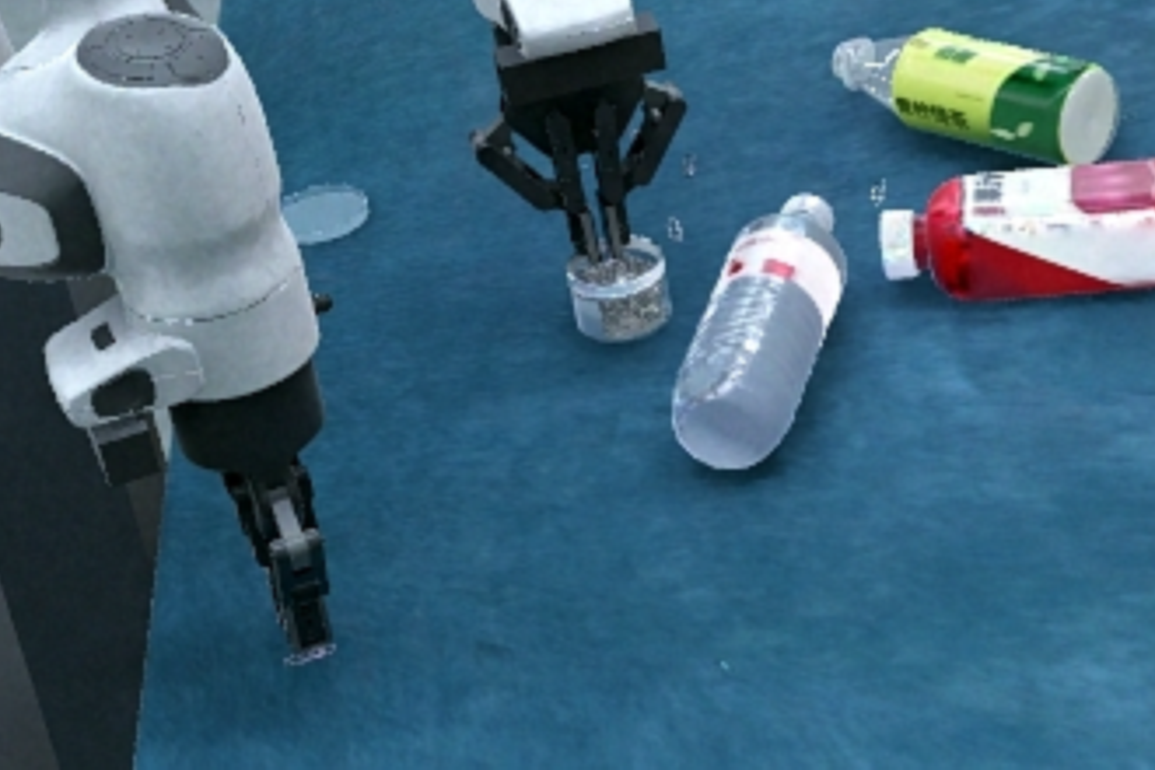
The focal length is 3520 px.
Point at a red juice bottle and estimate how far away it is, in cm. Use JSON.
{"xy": [981, 236], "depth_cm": 203.1}
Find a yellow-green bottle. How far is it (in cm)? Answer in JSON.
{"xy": [911, 71], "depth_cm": 220.5}
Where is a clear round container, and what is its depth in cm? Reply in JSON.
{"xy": [631, 316], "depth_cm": 206.9}
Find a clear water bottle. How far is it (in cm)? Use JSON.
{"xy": [743, 355], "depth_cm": 192.7}
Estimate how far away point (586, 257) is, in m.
2.101
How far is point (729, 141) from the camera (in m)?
2.270
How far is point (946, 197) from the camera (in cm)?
205.4
